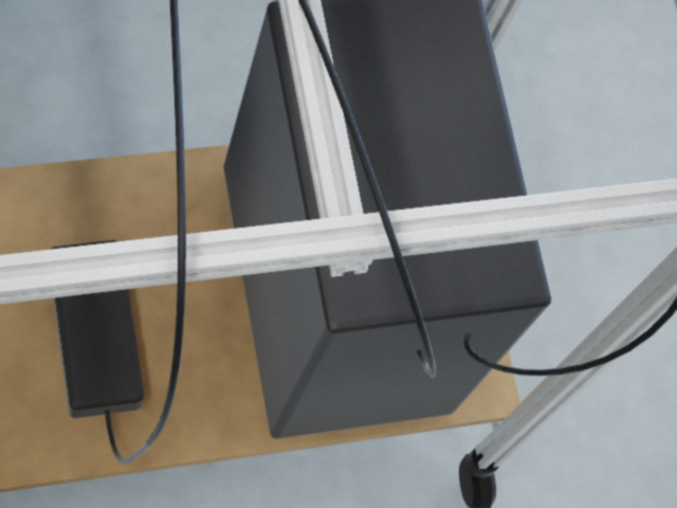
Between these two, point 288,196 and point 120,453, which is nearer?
point 288,196

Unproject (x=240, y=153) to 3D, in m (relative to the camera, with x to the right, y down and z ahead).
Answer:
(-0.080, -0.081, 1.423)

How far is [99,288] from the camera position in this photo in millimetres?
902

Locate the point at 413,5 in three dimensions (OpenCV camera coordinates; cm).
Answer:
(5.4, -17.9, 126.3)

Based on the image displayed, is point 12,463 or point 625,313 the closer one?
point 625,313

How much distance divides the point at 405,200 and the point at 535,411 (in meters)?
0.271

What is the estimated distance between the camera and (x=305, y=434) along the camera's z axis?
144.3 centimetres

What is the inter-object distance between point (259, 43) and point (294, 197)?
0.436ft

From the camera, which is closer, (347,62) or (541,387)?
(347,62)

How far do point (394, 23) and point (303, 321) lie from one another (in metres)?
0.223

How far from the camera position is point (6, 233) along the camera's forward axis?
1.468m

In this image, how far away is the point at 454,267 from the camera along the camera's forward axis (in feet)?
3.929

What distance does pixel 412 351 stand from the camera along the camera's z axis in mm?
1255

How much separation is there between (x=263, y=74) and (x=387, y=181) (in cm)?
14.2

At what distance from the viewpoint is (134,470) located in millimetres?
1418

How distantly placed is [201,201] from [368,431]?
0.245m

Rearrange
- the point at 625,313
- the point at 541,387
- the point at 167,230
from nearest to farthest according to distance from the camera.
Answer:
the point at 625,313 → the point at 541,387 → the point at 167,230

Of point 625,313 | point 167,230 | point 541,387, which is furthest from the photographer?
point 167,230

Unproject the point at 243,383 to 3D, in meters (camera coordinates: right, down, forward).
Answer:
(-0.079, 0.108, 1.458)

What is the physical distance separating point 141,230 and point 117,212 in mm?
25

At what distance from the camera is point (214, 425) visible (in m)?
1.441

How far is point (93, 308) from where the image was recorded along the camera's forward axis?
4.657 ft

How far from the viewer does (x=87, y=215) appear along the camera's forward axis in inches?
58.48
